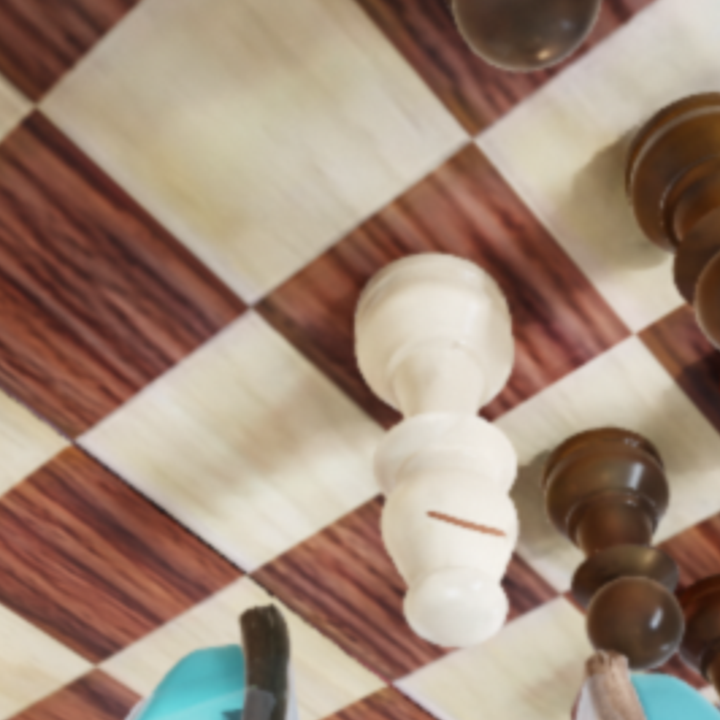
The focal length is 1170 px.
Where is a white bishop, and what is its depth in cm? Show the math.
Pixel: (450, 339)
Edges: (373, 452), (511, 449)
Apparent size = sqrt((511 - 373)^2 + (452 - 449)^2) = 138 px
Actual size ≈ 1.3 cm
Depth = focal length * actual size / apparent size = 1170 * 1.3 / 138 = 11.0 cm
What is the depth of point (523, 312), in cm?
12.8
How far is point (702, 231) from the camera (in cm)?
10.0
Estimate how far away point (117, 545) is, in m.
0.15
